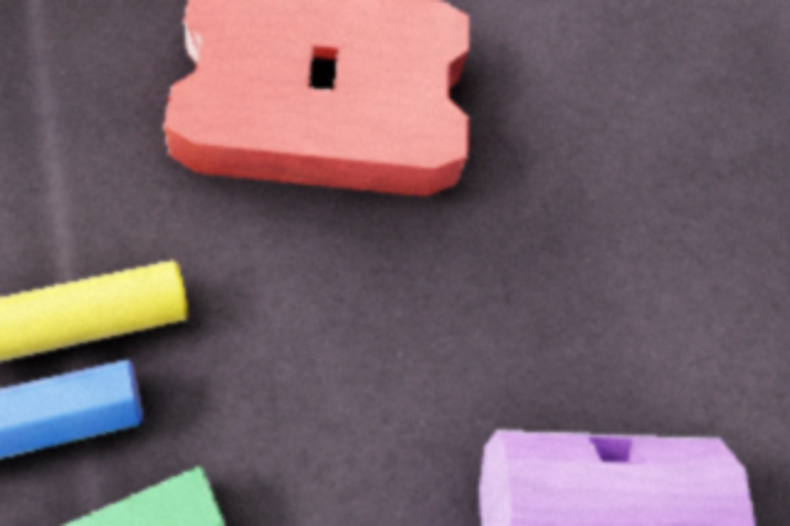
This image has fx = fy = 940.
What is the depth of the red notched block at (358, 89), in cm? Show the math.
Real size ≈ 7.3 cm
Opposite edges: (192, 73), (449, 99)
Size in pixels = √((449 − 192)² + (99 − 73)²) = 258 px
Distance from the camera = focal length × real size ÷ size in pixels = 940 × 7.3 ÷ 258 = 26.6 cm
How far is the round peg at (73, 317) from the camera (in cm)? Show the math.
Real size ≈ 1.5 cm
Opposite edges: (67, 284), (79, 342)
Size in pixels = √((79 − 67)² + (342 − 284)²) = 59 px
Distance from the camera = focal length × real size ÷ size in pixels = 940 × 1.5 ÷ 59 = 23.9 cm
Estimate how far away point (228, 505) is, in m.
0.229
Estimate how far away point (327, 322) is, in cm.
25.3
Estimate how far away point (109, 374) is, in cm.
22.7
